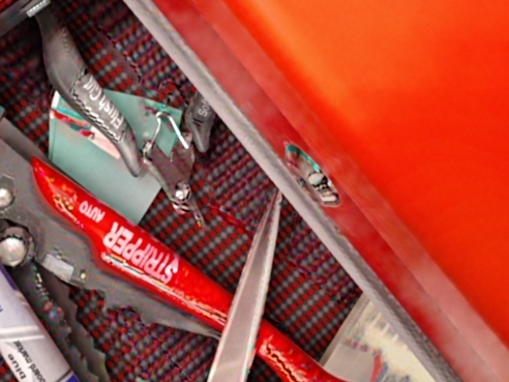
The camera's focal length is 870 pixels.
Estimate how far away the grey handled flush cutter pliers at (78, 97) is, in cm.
30.6
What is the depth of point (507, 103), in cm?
18.7
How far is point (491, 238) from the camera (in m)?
0.18
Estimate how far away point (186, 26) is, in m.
0.24
